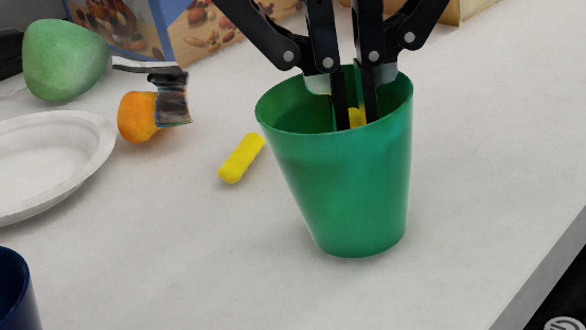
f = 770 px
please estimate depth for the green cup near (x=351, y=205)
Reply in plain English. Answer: Maybe 0.375 m.
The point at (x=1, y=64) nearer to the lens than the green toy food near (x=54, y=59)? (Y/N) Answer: N.
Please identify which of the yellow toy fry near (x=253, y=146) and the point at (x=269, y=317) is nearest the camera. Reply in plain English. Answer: I'd say the point at (x=269, y=317).
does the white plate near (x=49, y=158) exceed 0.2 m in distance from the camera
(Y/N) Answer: Y.
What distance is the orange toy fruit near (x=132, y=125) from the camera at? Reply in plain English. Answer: The depth is 0.542 m.
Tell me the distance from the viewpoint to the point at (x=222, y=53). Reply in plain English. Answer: The camera is 0.699 m from the point at (x=222, y=53).
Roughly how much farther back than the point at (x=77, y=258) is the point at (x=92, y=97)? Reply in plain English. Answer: The gap is 0.214 m.
